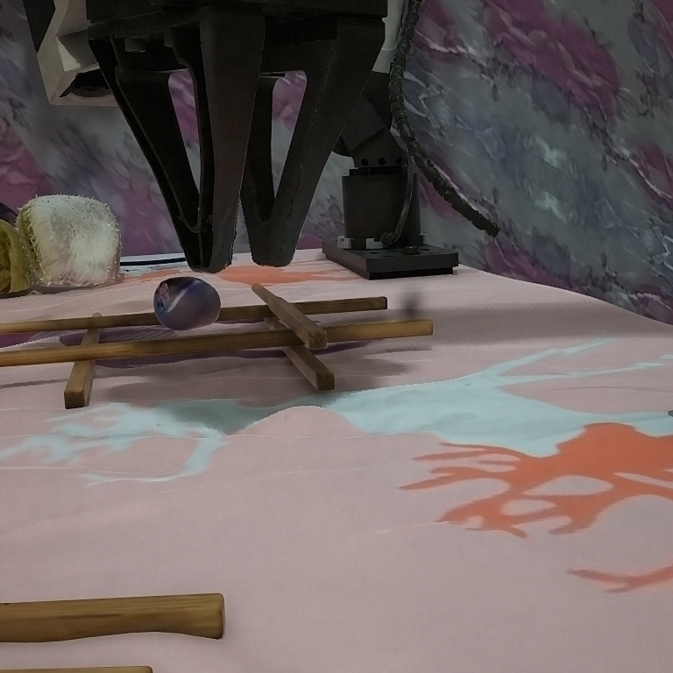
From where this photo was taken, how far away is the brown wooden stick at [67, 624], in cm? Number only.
17.8
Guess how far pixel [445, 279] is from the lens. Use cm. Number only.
70.4
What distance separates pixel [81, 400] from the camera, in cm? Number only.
36.3
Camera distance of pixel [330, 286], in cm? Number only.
68.9
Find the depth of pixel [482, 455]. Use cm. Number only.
27.8
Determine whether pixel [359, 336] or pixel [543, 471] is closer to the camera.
pixel [543, 471]
